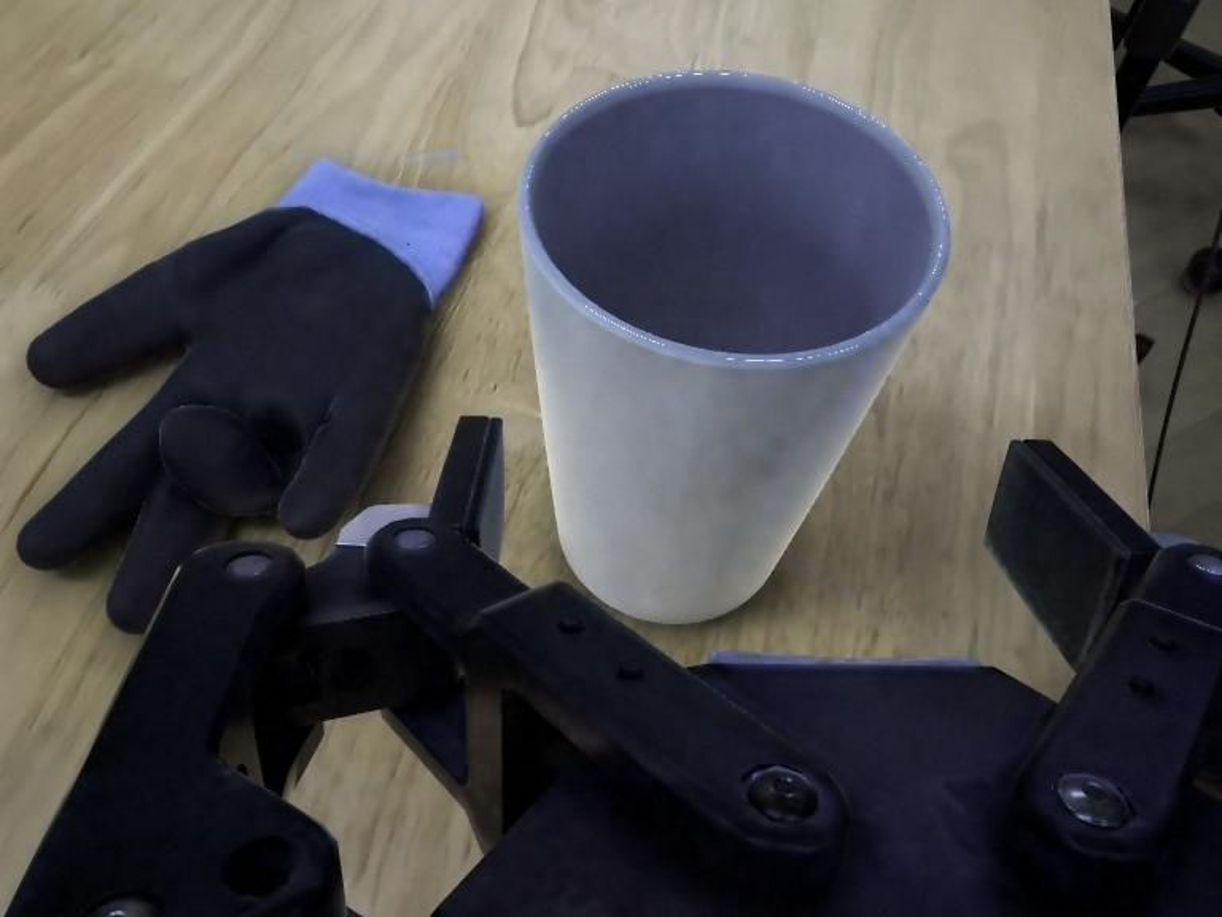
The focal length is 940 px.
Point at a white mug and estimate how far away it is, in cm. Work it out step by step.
Position in the image: (748, 223)
Endpoints: (558, 528), (810, 86)
Span in the image = √((810 - 558)² + (528 - 86)²) = 509 px
Physical span ≈ 12.2 cm
Distance = focal length · physical span / span in the image = 940 · 12.2 / 509 = 22.5 cm
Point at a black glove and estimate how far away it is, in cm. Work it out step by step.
Position in the image: (315, 413)
Endpoints: (19, 532), (462, 261)
Span in the image = √((462 - 19)² + (532 - 261)²) = 519 px
Physical span ≈ 16.3 cm
Distance = focal length · physical span / span in the image = 940 · 16.3 / 519 = 29.5 cm
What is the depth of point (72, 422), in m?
0.30
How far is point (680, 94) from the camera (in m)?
0.21
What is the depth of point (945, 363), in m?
0.33
